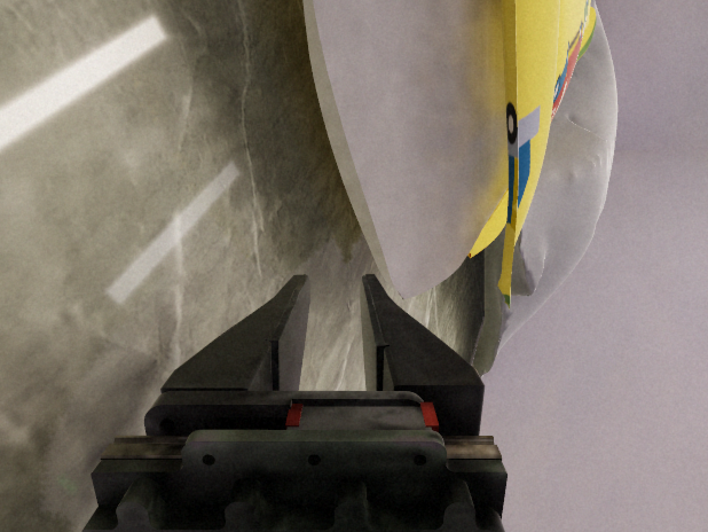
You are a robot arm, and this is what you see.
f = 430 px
What depth does the camera see the yellow pillow at (542,25) at?
(a) 18.6 cm
(b) 9.7 cm
(c) 5.1 cm
Answer:
a
What depth does the camera see the spot at pixel (111,161) at?
(a) 14.1 cm
(b) 22.4 cm
Answer:
a
What depth does the camera see the spot at pixel (268,315) at?
(a) 24.8 cm
(b) 13.2 cm
Answer:
b
What depth does the camera see the spot at pixel (105,159) at?
(a) 13.9 cm
(b) 24.4 cm
(c) 4.5 cm
(d) 7.9 cm
Answer:
a
What depth does the camera see the spot at pixel (139,49) at?
(a) 9.9 cm
(b) 14.4 cm
Answer:
b
